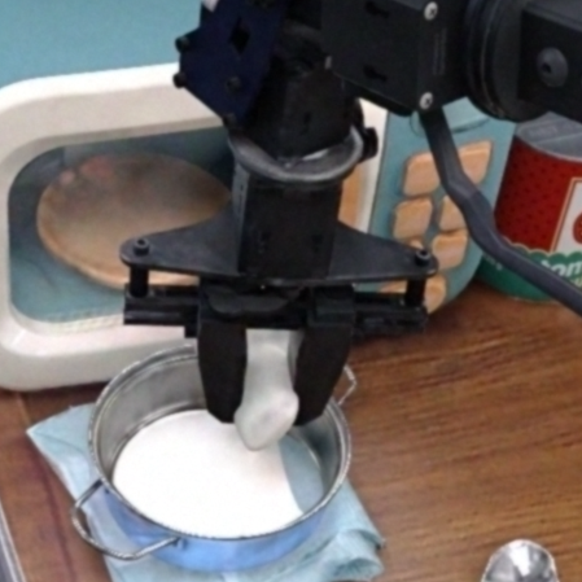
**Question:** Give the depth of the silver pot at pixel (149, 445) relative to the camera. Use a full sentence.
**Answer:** The camera is separated from the silver pot at pixel (149, 445) by 23.9 in.

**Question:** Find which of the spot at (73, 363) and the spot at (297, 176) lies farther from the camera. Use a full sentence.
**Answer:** Given the spot at (73, 363) and the spot at (297, 176), the farther one from the lens is the spot at (73, 363).

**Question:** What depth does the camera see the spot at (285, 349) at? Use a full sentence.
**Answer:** The spot at (285, 349) sits 21.2 in from the camera.

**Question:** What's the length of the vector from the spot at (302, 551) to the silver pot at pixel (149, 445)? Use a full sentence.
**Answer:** The silver pot at pixel (149, 445) lies at a distance from the spot at (302, 551) of about 3.1 in.

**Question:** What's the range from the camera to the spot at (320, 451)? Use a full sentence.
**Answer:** From the viewpoint of this photo, the spot at (320, 451) is 23.8 in away.

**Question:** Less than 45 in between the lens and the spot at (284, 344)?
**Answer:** yes

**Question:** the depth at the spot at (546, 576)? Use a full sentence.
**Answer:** The spot at (546, 576) lies at roughly 22.8 in from the camera.

